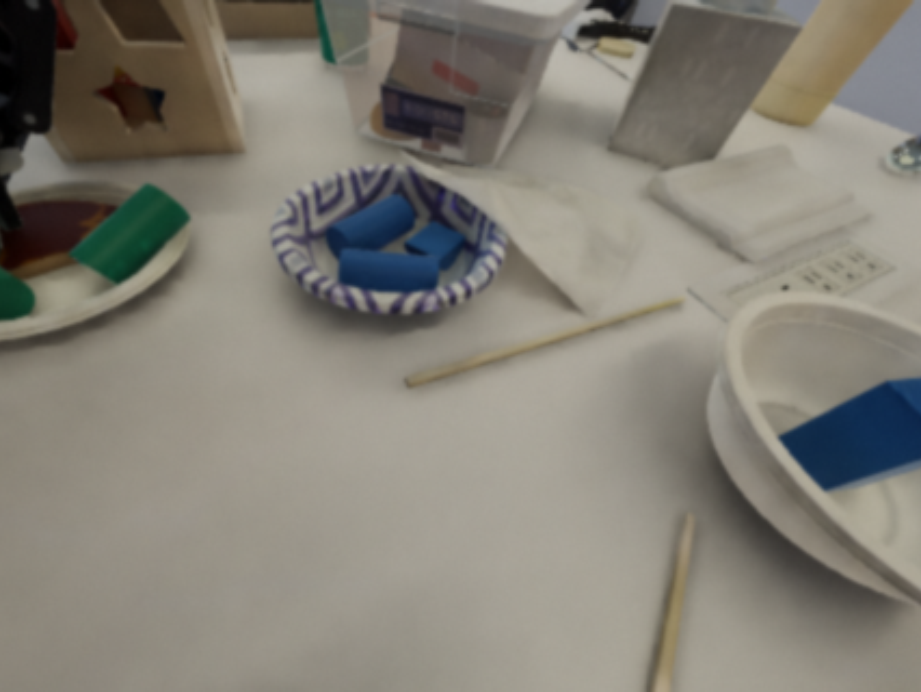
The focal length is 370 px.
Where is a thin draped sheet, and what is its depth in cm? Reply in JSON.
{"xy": [556, 236], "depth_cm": 26.3}
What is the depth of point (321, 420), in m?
0.189
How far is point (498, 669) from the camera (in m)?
0.136
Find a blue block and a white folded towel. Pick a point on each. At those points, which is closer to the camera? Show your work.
Blue block: pixel (846, 431), depth ≈ 16.7 cm
White folded towel: pixel (755, 219), depth ≈ 33.7 cm
Compare the depths: 16.7 < 33.7
Closer to the camera: blue block
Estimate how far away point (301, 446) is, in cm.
18.0
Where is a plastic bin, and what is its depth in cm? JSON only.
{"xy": [459, 81], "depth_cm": 30.7}
